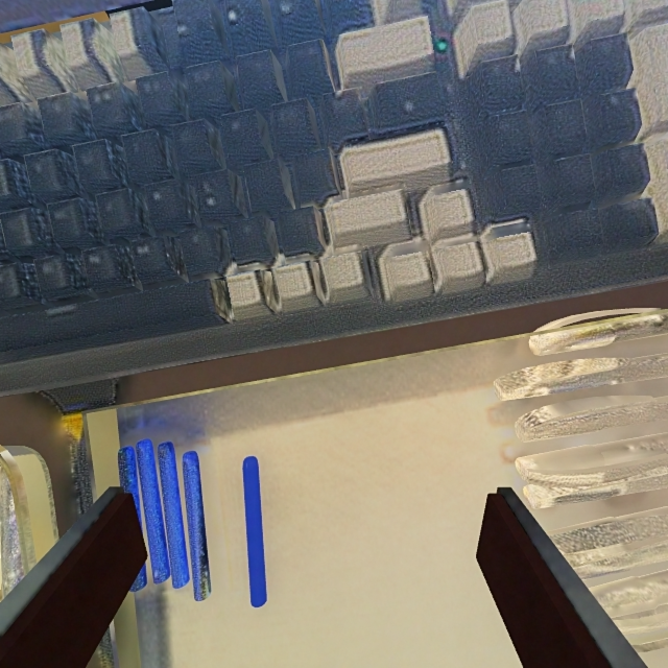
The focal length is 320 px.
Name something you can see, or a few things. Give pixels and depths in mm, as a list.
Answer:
- solid blue rod [256, 548]: 125 mm

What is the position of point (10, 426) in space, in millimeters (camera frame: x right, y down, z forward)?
(-148, 42, 145)

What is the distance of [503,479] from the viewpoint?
0.420ft

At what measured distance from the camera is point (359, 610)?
126mm

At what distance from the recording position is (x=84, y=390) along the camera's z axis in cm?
14.5

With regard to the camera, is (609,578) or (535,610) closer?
(535,610)

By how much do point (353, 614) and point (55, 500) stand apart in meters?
0.14

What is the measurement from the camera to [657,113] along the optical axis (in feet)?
0.37

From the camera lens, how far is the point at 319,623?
4.98 inches

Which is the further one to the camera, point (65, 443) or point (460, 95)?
point (65, 443)

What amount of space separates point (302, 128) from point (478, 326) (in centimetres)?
10.5

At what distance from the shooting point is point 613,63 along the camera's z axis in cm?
11.1

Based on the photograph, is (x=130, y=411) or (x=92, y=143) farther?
(x=130, y=411)

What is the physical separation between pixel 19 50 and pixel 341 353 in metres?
0.17

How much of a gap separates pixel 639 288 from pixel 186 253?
186 millimetres

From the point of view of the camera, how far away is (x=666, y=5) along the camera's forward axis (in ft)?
0.36

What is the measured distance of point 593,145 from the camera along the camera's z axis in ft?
0.38

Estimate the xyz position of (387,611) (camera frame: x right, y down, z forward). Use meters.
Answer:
(0.021, 0.110, 0.125)
